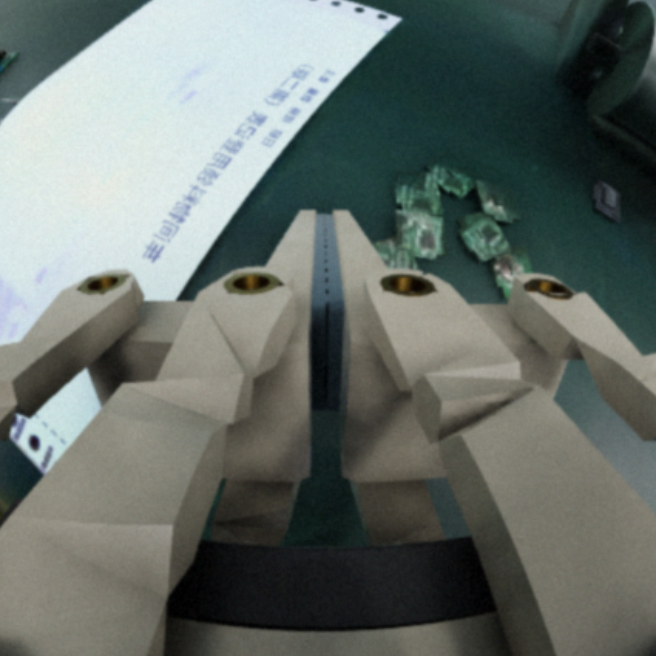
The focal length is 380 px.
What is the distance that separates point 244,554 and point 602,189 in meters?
0.16

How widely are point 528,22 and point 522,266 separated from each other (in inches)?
6.62

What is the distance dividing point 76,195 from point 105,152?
0.02 m

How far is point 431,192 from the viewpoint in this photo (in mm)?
113

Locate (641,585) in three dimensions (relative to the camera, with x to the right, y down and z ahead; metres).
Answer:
(0.014, 0.012, 0.011)

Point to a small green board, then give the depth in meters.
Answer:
(425, 199), 0.112 meters

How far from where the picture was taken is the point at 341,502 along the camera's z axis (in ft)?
0.31

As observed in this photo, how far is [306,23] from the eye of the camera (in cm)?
13.3

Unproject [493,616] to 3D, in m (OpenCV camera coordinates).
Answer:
(0.009, 0.015, 0.015)

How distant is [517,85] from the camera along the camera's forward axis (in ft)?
0.43

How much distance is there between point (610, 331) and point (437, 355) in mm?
22

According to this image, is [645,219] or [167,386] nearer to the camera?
[167,386]

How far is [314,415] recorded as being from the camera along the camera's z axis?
100mm

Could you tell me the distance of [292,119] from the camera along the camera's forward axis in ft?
0.39

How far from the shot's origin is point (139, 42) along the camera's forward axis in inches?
5.14

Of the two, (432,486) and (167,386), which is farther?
(432,486)

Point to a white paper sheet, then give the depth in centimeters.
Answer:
(28,207), 10.8 centimeters

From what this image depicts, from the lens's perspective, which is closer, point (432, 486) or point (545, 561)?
point (545, 561)

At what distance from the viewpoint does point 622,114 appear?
11.0 centimetres

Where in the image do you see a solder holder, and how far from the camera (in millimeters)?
(650,101), 93 millimeters
